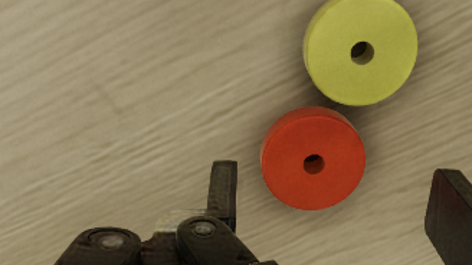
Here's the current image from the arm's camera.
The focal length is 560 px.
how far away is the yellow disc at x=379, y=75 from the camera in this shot Roughly 7.1 in.
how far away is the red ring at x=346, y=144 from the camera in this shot Roughly 7.5 in.
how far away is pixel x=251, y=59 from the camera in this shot Roughly 7.4 in.
